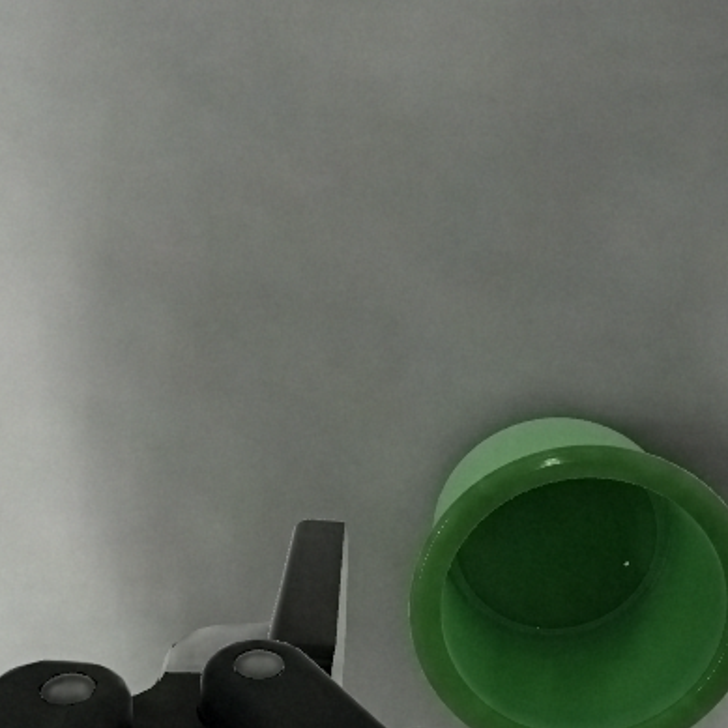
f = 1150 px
Q: In the wrist image, what vertical offset does the small green container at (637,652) have from the end effector's pointing axis? [mm] Format: JSON Use signs: + is down.
A: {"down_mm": 31}
Q: In the end effector frame, what up/down move lines me up with the point at (107,586)? [mm] Format: JSON Positive means down.
A: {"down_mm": 29}
Q: Determine the axial distance between the fingertips and the small green container. [mm] Format: JSON
A: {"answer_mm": 29}
Q: The point at (68,524), left of the hand or right of it? Format: JSON
A: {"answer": "left"}
Q: Is the gripper more to the left than the small green container is? Format: JSON
A: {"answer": true}
Q: Should the end effector go left or right so it's aligned with the point at (107,586)? Format: JSON
A: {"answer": "left"}
